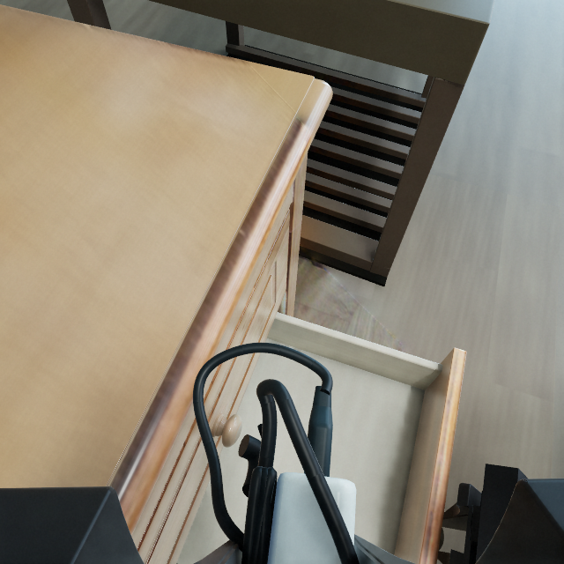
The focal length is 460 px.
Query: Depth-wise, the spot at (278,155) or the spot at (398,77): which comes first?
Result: Of the spot at (278,155) and the spot at (398,77), the one in front from the camera's view is the spot at (278,155).
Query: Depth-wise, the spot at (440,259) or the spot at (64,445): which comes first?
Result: Of the spot at (440,259) and the spot at (64,445), the one in front from the camera's view is the spot at (64,445).
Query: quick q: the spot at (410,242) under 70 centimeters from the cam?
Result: nope
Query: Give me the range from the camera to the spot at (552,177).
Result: From the lens, the spot at (552,177) is about 104.1 centimeters away.
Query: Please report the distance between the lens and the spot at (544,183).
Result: The camera sees the spot at (544,183) at a depth of 103.1 centimeters.
